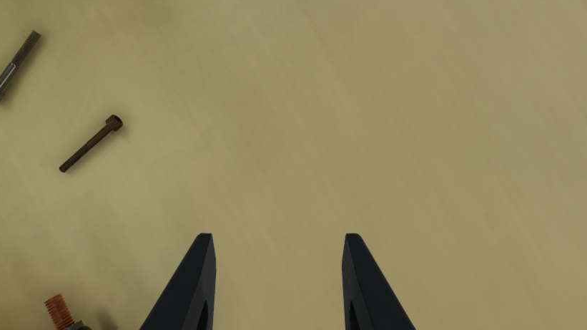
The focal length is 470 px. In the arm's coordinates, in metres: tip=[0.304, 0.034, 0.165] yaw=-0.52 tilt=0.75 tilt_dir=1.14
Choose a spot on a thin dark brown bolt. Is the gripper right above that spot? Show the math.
Thin dark brown bolt: pixel (116, 124)
Where the gripper would land: (298, 200)
Error right in the image ≈ -0.085 m
Error up in the image ≈ 0.036 m
Image right, in the arm's axes = (cos(yaw), sin(yaw)) = (cos(-0.52), sin(-0.52)) = (0.868, -0.497)
Image up, in the arm's axes = (-sin(yaw), cos(yaw)) = (0.497, 0.868)
Move = error right × image right + error up × image up = -0.085 × (0.868, -0.497) + 0.036 × (0.497, 0.868) = (-0.056, 0.073) m
Goal = tip + move = (0.304, 0.034) + (-0.056, 0.073) = (0.248, 0.107) m
Distance to move = √((-0.056)² + 0.073²) = 0.092 m
Lined up (within 0.02 m)? 0.092 ≥ 0.02, so no
